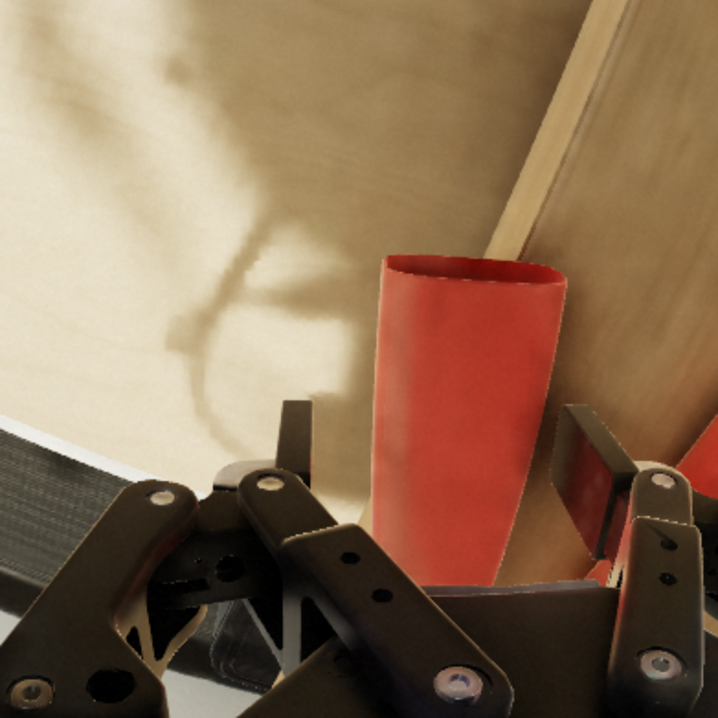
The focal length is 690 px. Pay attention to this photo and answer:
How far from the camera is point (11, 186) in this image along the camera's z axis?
0.220 meters

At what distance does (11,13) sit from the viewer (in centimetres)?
19.5

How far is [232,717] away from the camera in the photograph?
1085 millimetres

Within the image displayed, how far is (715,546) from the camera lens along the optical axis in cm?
11.8

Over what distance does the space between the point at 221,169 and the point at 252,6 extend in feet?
0.184

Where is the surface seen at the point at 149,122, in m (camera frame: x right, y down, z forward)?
(-0.070, -0.079, 0.214)

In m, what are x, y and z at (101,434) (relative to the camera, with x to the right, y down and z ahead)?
(-0.102, 0.031, 0.261)

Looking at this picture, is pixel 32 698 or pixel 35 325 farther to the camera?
pixel 35 325

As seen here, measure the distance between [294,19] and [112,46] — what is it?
0.062 m

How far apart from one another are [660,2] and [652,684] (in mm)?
144

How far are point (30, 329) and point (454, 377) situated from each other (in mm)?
173

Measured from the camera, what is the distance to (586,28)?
0.159 meters

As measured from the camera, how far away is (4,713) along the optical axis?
64 millimetres

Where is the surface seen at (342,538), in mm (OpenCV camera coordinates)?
(-2, 26, 97)

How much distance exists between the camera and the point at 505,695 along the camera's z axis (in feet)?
0.226

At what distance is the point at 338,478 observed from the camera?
273 millimetres

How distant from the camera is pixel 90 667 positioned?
7.3 centimetres

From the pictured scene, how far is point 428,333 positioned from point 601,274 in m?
0.051

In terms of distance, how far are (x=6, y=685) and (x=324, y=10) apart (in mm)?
205
